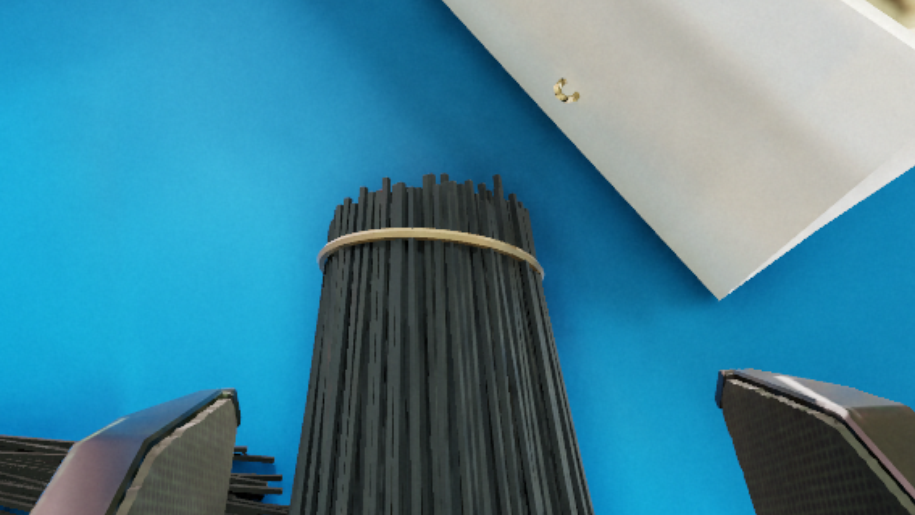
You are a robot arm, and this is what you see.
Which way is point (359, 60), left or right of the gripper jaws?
left
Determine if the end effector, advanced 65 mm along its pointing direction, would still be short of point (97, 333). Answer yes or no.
No.
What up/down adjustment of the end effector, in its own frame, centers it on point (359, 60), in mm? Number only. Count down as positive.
-33
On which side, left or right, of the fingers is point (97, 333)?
left
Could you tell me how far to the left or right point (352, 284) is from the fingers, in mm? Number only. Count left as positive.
+21
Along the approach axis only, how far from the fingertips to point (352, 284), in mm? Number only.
31
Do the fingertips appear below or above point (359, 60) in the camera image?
Below.
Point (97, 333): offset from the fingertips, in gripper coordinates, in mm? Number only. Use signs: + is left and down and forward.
[+73, +13, +46]
